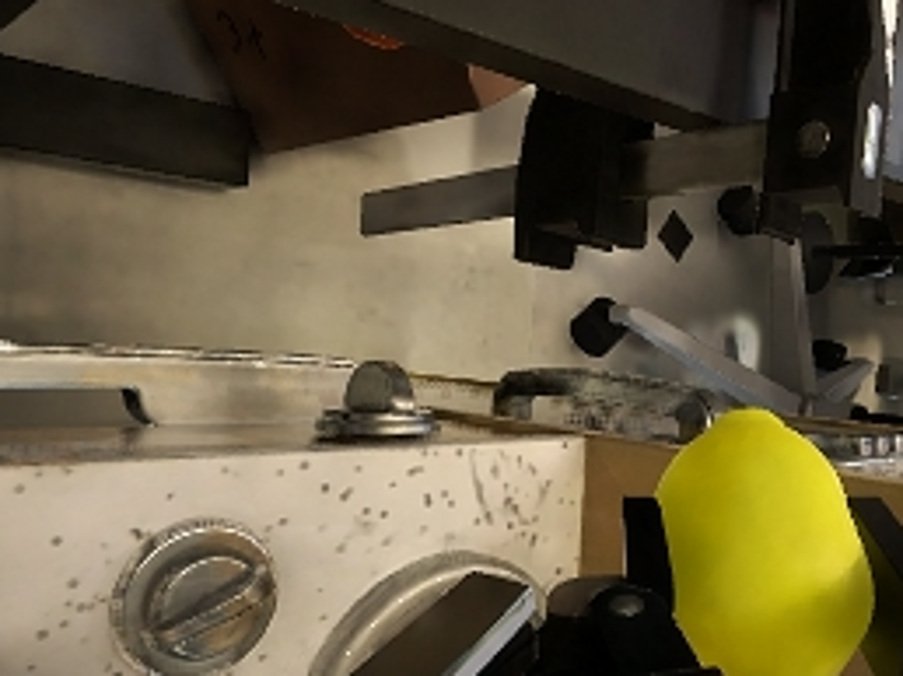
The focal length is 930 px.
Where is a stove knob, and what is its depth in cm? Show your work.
Pixel: (194, 590)
Opposite edges: (154, 589), (254, 623)
Apparent span = sqrt((254 - 154)^2 + (623 - 589)^2) = 106 px
Actual span ≈ 3.5 cm
Distance = focal length * actual span / apparent span = 930 * 3.5 / 106 = 30.7 cm
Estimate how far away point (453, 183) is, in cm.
33.7
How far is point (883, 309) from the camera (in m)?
1.77
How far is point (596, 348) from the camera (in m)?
1.17
